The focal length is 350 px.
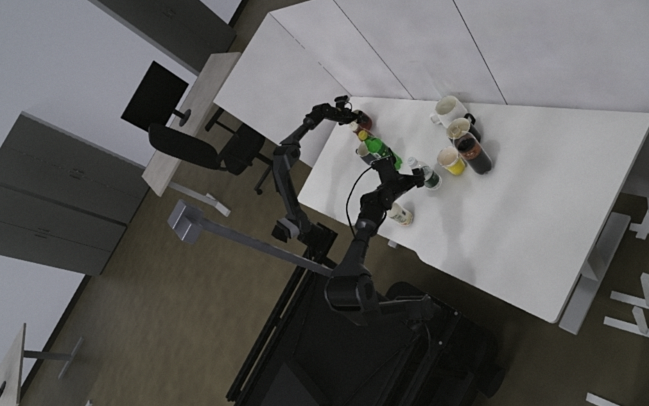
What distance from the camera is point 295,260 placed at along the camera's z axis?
3.357 feet

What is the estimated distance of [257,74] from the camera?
1.507 metres

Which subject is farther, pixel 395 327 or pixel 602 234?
pixel 602 234

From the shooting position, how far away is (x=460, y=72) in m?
1.147

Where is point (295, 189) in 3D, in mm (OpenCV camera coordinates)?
(-251, -120, 3095)

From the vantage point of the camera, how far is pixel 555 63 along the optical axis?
904 millimetres

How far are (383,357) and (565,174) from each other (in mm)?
770

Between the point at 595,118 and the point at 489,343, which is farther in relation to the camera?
the point at 489,343

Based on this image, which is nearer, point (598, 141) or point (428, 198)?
point (598, 141)

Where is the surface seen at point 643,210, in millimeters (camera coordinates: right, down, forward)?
(1317, 32, 1415)

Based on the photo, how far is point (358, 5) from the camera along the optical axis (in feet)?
3.605

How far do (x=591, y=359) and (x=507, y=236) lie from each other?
31.48 inches

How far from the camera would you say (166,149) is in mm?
2627

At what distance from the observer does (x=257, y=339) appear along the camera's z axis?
151.3 centimetres

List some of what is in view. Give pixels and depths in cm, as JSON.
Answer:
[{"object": "white mug", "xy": [444, 107], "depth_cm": 129.9}, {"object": "cola bottle", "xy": [480, 157], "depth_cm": 105.9}]

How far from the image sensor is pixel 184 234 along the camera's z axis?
2.438 ft

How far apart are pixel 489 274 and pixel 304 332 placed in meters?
0.740

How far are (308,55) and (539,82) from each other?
3.153ft
